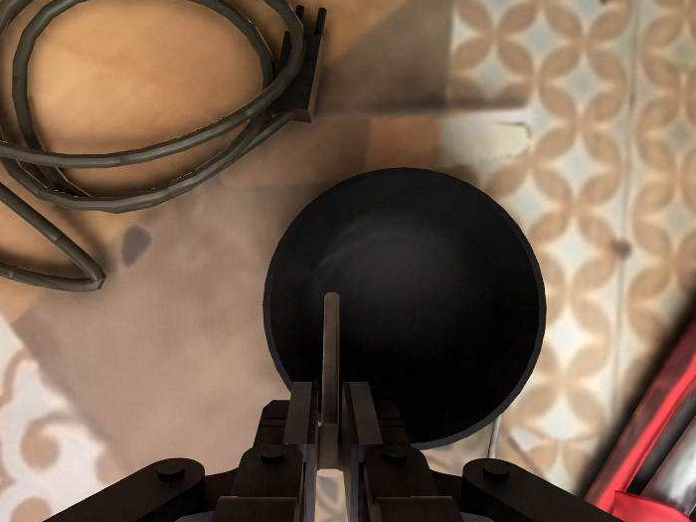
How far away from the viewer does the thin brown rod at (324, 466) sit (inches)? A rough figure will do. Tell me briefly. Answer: I'd say 6 inches.
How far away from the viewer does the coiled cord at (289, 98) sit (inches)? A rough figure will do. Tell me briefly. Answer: I'd say 10 inches.
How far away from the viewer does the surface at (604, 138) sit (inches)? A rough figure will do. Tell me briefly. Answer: I'd say 10 inches.
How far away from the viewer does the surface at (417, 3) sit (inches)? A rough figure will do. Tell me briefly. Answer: I'd say 10 inches.
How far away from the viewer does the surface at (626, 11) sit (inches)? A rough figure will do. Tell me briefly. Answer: I'd say 10 inches.
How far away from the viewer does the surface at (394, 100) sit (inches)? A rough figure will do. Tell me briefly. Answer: I'd say 10 inches.
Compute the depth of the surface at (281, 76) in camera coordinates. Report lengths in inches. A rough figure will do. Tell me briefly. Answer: Looks like 10 inches.
